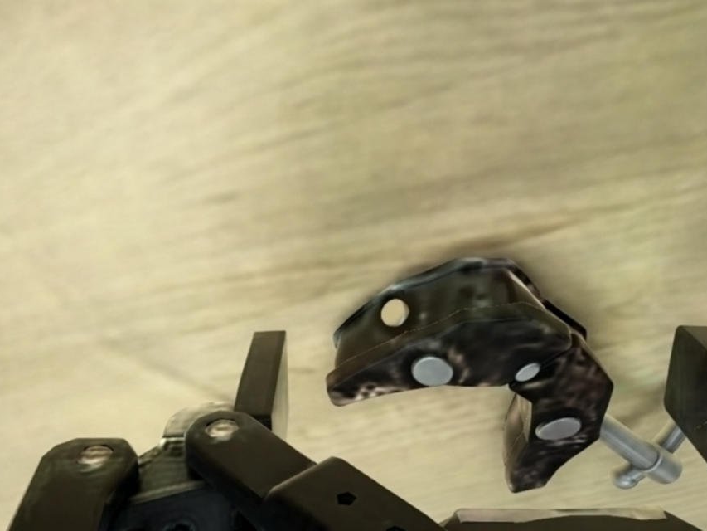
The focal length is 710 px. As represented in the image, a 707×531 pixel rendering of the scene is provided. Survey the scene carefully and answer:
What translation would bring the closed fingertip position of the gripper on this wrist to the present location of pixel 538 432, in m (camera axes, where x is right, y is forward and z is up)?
(0.018, 0.004, -0.023)

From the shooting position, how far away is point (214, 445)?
0.107 meters

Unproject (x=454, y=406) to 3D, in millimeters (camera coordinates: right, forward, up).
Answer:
(29, 203, -40)

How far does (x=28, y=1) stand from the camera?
140mm

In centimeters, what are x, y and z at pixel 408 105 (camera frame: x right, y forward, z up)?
(1.2, 15.3, 3.4)

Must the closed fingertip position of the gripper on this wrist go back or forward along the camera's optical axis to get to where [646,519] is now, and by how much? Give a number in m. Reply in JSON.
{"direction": "back", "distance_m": 0.075}

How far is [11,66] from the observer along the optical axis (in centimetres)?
14.8

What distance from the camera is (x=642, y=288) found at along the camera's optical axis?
18.0 cm

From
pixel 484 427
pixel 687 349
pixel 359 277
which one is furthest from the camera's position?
pixel 484 427

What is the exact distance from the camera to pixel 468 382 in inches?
6.51

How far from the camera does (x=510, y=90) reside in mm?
151

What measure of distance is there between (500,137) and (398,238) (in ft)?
0.112

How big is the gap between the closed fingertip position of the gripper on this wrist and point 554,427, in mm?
31

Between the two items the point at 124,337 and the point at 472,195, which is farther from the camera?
the point at 124,337

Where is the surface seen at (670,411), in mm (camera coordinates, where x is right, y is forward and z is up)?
(72, 159, -33)

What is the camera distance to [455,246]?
0.567 ft

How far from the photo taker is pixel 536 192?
165 millimetres

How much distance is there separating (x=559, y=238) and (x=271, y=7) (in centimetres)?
8.5

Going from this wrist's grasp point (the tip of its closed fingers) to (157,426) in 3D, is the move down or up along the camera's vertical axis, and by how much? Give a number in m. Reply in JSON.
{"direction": "down", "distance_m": 0.028}

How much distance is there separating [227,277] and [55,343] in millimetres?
52

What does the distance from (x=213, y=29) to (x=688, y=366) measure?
121mm

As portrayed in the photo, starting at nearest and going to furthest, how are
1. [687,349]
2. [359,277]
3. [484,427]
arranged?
[687,349], [359,277], [484,427]

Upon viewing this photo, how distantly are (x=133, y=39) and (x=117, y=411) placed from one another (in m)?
0.107

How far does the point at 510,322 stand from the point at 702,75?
0.216ft

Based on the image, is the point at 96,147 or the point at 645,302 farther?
the point at 645,302

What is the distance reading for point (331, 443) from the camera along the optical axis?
21.2 cm

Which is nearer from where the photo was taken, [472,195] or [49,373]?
[472,195]
